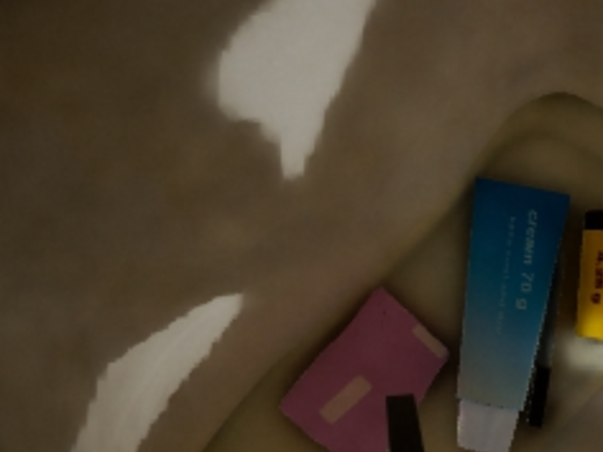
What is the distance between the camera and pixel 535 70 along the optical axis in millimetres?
274

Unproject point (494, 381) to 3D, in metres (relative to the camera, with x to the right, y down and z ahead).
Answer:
(0.090, 0.072, 0.283)

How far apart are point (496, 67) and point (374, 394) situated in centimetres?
16.7

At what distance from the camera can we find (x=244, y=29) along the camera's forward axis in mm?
151

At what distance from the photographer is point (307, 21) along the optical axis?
162 millimetres

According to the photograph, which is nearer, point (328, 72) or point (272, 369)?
point (328, 72)

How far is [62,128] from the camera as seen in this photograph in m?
0.136

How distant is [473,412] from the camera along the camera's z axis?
0.286 meters

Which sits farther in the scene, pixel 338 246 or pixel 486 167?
pixel 486 167

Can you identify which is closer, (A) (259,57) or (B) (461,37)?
(A) (259,57)

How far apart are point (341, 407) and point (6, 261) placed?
0.682ft

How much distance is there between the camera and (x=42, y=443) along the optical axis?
0.163 metres

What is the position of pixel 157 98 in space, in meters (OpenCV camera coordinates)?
(-0.031, -0.028, 0.149)

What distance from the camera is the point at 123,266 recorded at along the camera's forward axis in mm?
184

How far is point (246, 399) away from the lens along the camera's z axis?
0.332 meters

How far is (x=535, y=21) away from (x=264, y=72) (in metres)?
0.118

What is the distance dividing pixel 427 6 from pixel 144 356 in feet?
0.474
